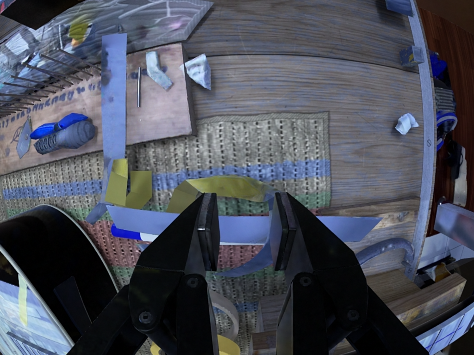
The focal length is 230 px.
<question>In this image, how far are the gripper's fingertips from point [133, 233]? Tell me briefly.</question>
<answer>Measured at the fingertips, my distance to point [133, 233] is 123 millimeters.</answer>
<question>In this image, how far are the gripper's fingertips from the blue-grey strip near [118, 52]? Tell me briefly.</question>
<answer>Measured at the fingertips, my distance to the blue-grey strip near [118, 52] is 153 millimeters.</answer>
<question>In this image, how far are the gripper's fingertips from the grey-brown tape roll near [222, 304]? Tell me briefly.</question>
<answer>Measured at the fingertips, my distance to the grey-brown tape roll near [222, 304] is 136 millimeters.</answer>
